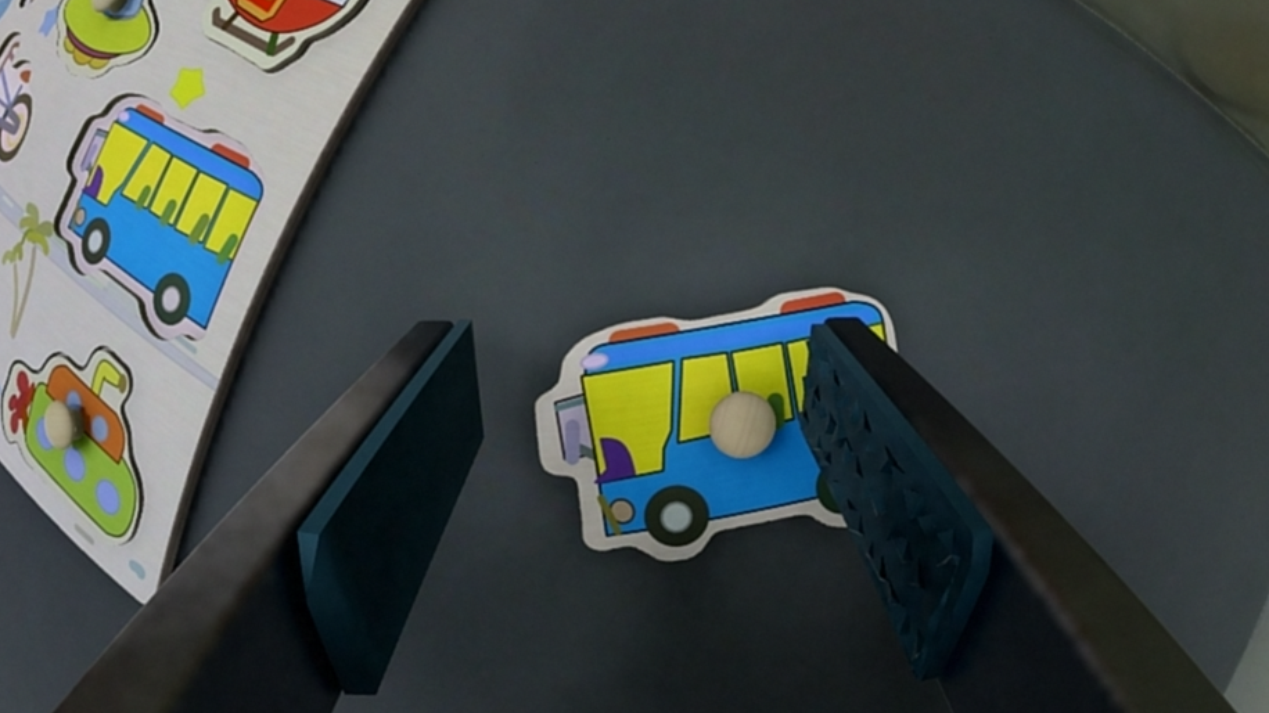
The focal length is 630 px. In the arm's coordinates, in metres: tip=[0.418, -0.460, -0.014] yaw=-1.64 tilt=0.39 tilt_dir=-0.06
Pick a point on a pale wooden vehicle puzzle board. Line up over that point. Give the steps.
Pale wooden vehicle puzzle board: pixel (119, 169)
Going straight down, the gripper lands at: (638, 374)
Error right in the picture ~ -0.149 m
Error up in the picture ~ 0.054 m
Picture right, in the arm's axes = (cos(yaw), sin(yaw)) = (cos(-1.64), sin(-1.64)) = (-0.069, -0.998)
Picture up, in the arm's axes = (-sin(yaw), cos(yaw)) = (0.998, -0.069)
Move = error right * picture right + error up * picture up = -0.149 * (-0.069, -0.998) + 0.054 * (0.998, -0.069) = (0.064, 0.145) m
Target = tip + move = (0.418, -0.460) + (0.064, 0.145) = (0.482, -0.315) m
Length of the move = sqrt(0.064**2 + 0.145**2) = 0.158 m
Lined up before moving (within 0.02 m)? 0.158 >= 0.02, so no
